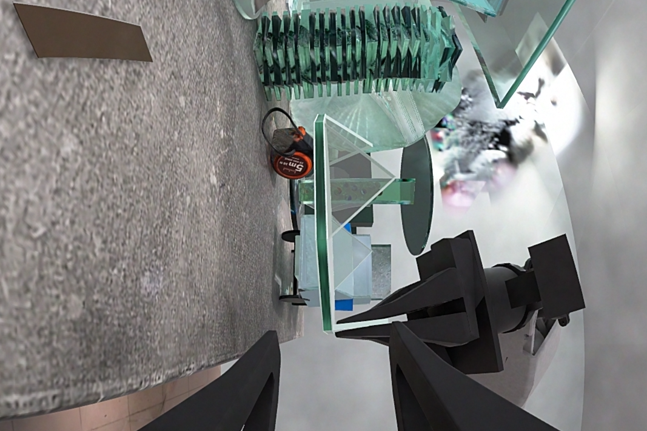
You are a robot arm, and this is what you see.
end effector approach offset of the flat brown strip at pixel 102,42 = 3 cm
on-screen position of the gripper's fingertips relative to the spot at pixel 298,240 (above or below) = below
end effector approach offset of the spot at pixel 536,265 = 5 cm
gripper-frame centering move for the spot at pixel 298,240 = left: 5 cm, down: 13 cm
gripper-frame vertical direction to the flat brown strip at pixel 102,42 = up
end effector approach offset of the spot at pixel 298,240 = 33 cm
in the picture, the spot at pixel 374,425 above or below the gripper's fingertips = below
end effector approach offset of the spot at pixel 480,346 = 6 cm
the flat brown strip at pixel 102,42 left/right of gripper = left
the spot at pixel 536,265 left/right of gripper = right
